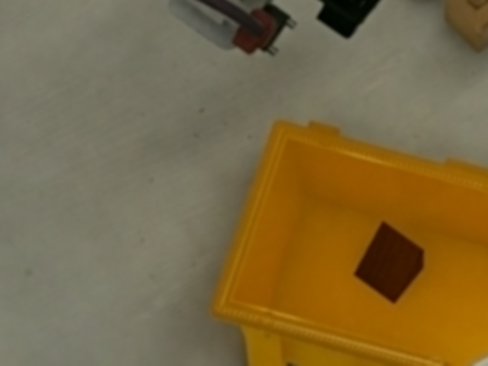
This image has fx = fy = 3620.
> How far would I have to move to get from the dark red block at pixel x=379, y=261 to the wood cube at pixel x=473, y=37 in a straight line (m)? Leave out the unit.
0.15
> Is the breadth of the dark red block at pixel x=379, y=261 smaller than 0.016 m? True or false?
false
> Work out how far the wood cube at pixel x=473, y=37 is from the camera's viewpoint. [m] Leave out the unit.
2.10
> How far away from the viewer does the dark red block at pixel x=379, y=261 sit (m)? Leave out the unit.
2.04
